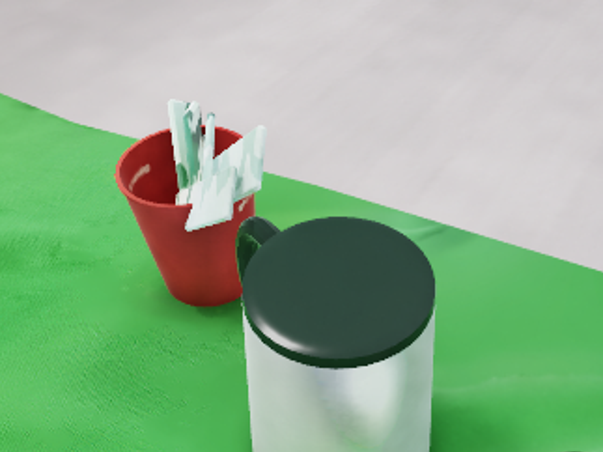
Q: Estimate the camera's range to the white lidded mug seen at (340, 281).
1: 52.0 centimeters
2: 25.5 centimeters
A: 2
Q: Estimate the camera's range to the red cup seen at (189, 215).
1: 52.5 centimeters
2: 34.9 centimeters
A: 2
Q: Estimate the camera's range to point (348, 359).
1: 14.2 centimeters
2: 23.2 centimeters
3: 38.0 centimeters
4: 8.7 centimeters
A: 2
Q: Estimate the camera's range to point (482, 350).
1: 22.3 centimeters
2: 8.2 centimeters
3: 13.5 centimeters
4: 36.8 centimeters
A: 4
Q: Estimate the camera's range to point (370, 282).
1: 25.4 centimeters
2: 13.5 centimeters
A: 1
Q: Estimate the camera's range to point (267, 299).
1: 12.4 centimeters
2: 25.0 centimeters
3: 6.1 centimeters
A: 2
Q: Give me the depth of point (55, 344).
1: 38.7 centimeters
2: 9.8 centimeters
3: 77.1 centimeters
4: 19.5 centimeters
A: 1
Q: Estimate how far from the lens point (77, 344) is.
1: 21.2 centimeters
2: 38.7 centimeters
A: 2
